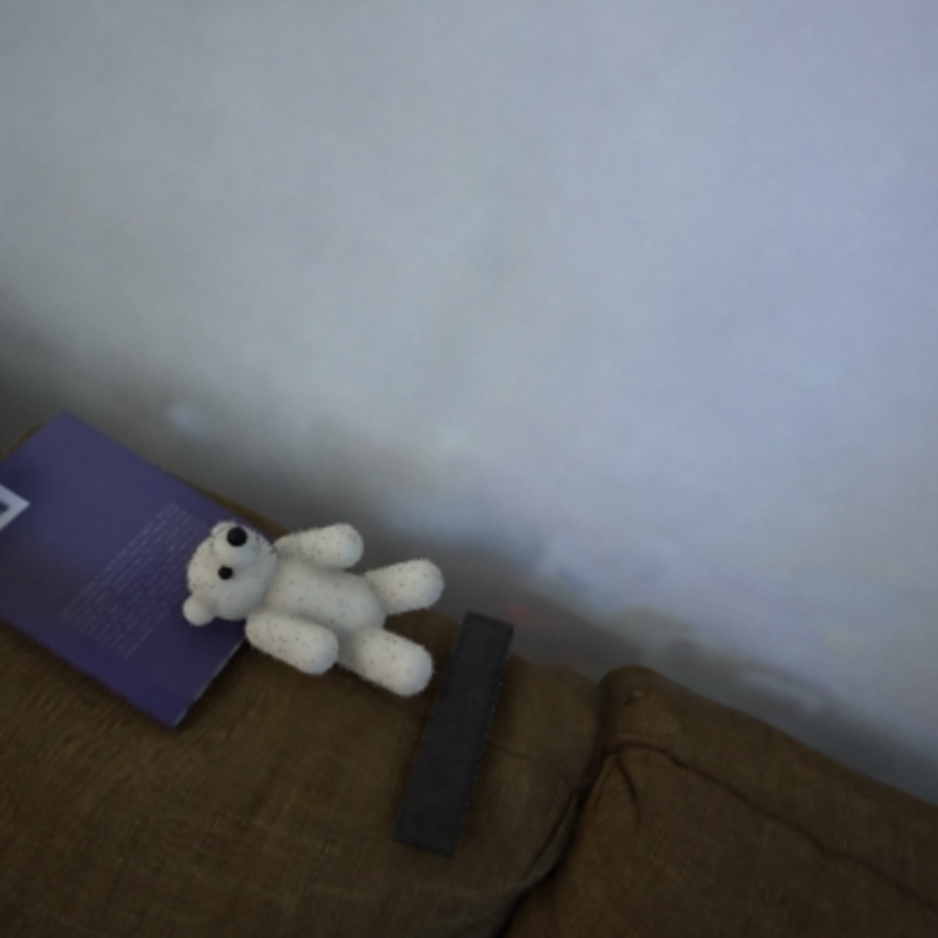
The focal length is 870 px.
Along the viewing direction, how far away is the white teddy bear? 59.0 centimetres.
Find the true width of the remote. 4.3 centimetres.
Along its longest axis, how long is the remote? 17.6 centimetres.
